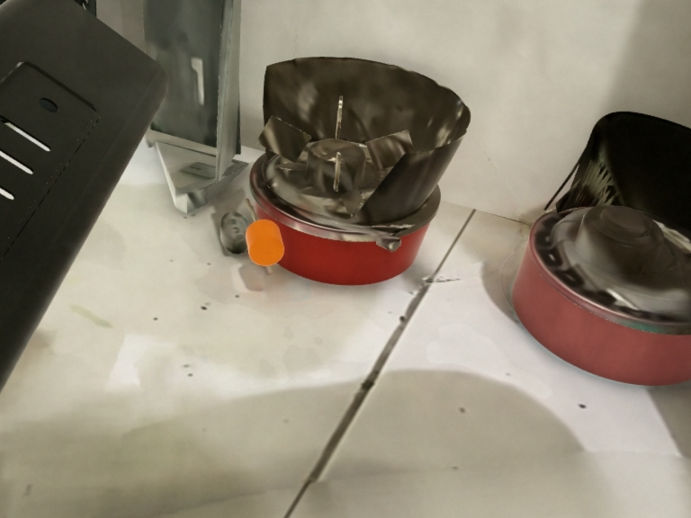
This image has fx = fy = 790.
The mini stove at pixel (364,191) and the spot at (369,228) are 4 cm apart.
The vector from the spot at (96,160) to the spot at (453,108) has a length of 33 cm.
The depth of the mini stove at pixel (364,191) is 51 cm.
Of the spot at (689,213) and the spot at (96,160), the one sitting further away is the spot at (689,213).
Along the camera's viewing axis, the spot at (453,108) is 53 cm out.
The range from the camera to the spot at (369,228) is 49 cm.
Looking through the camera, the spot at (311,237) is about 49 cm away.
The Euclidean distance from the spot at (685,218) to the spot at (280,153) measures 27 cm.
